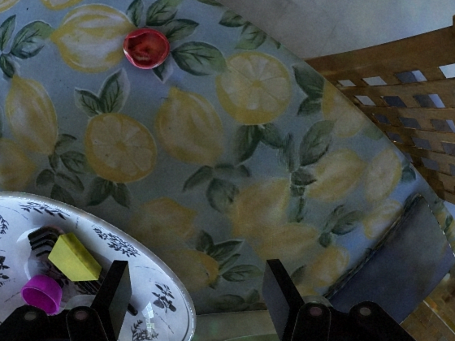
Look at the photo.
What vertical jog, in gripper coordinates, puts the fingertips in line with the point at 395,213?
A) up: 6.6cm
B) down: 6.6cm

B

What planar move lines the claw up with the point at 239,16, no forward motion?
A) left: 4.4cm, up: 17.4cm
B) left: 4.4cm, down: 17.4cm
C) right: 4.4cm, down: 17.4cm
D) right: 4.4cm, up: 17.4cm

D

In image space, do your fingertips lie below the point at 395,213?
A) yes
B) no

A

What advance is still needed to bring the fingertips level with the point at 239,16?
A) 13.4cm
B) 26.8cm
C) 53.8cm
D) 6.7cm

A

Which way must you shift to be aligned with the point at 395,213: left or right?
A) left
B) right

B

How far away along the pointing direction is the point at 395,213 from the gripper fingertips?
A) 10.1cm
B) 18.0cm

B

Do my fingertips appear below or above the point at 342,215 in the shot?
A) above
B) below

B

